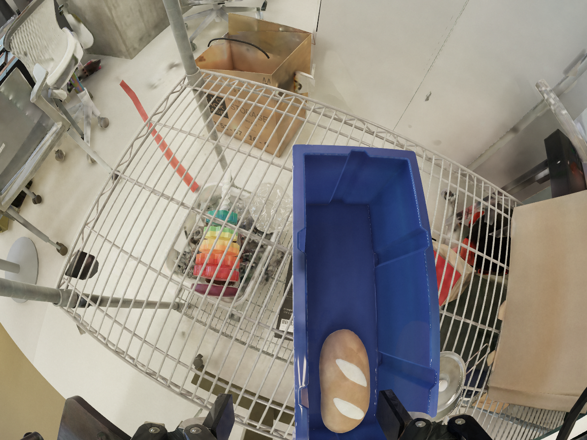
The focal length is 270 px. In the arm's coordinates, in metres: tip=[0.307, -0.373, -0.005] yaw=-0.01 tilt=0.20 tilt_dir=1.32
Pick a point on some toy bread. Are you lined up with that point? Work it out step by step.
Toy bread: at (335, 359)
Going straight down, the gripper lands at: (299, 375)
Error right in the image ~ 0.045 m
Error up in the image ~ -0.005 m, after correcting for the viewing angle (in raw pixels, the point is above the landing spot)
Image right, in the arm's axes = (cos(yaw), sin(yaw)) = (cos(-0.01), sin(-0.01)) = (1.000, -0.010)
Image up, in the arm's axes = (-sin(yaw), cos(yaw)) = (0.010, 1.000)
Move = error right * image right + error up * image up = 0.045 * (1.000, -0.010) + (-0.005) * (0.010, 1.000) = (0.045, -0.005) m
Target = tip + move = (0.307, -0.373) + (0.045, -0.005) = (0.352, -0.378) m
Distance to move = sqrt(0.045**2 + (-0.005)**2) = 0.045 m
Lined up (within 0.02 m)? 0.045 >= 0.02, so no
